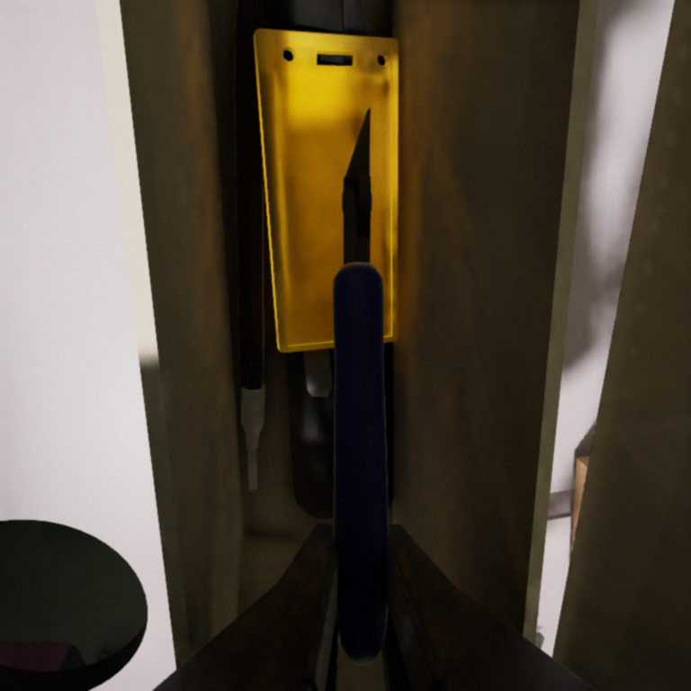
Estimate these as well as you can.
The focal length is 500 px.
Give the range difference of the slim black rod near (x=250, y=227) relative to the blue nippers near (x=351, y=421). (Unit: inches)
It's 1.8 inches farther away.
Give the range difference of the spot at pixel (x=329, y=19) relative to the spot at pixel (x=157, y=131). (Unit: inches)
It's 2.6 inches farther away.
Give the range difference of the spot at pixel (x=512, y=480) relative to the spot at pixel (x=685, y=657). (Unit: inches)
It's 0.9 inches farther away.
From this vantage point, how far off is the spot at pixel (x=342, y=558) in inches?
Depth: 3.7 inches.
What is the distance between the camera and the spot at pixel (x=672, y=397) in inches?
2.4 inches or so.
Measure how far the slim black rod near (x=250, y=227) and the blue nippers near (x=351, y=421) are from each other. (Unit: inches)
About 2.9 inches apart.
